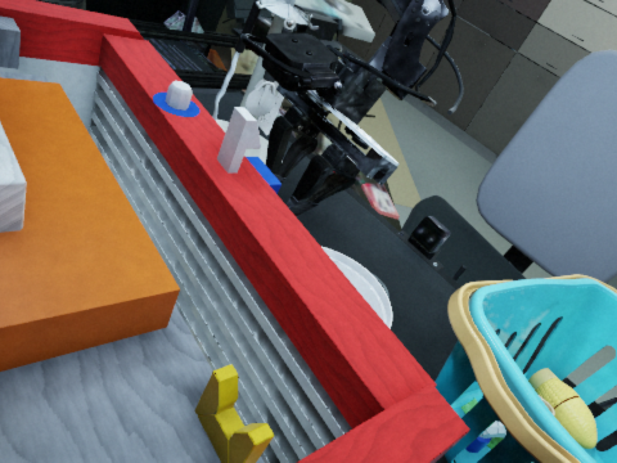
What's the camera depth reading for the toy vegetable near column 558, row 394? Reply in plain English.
The camera is separated from the toy vegetable near column 558, row 394 by 17.6 inches.

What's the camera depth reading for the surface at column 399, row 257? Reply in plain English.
The camera is separated from the surface at column 399, row 257 by 23.6 inches.

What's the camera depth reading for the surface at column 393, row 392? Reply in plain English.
The camera is separated from the surface at column 393, row 392 by 6.6 inches.

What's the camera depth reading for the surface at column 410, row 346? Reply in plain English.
The camera is separated from the surface at column 410, row 346 by 18.9 inches.

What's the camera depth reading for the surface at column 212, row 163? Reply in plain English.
The camera is separated from the surface at column 212, row 163 by 9.2 inches.

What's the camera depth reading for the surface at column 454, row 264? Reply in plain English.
The camera is separated from the surface at column 454, row 264 by 41.3 inches.

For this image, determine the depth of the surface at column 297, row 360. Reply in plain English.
In camera coordinates, the surface at column 297, row 360 has a depth of 7.6 inches.

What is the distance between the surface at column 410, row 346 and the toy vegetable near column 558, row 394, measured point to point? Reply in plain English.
The surface at column 410, row 346 and the toy vegetable near column 558, row 394 sit about 5.8 inches from each other.

